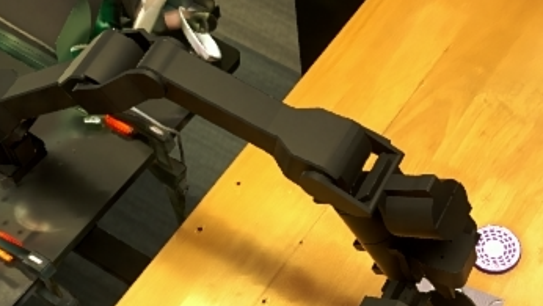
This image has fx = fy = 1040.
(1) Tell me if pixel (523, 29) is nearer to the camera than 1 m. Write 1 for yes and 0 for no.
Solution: 0
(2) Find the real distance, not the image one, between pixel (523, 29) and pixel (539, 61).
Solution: 0.06 m.
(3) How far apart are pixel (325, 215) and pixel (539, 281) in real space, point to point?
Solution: 0.28 m.
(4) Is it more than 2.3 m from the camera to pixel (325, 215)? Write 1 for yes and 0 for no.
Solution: 0
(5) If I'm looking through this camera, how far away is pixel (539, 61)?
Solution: 1.41 m.
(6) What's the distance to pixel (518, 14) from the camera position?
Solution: 1.46 m.
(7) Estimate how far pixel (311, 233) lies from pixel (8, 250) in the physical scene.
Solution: 0.37 m.
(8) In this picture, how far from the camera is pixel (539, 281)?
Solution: 1.22 m.
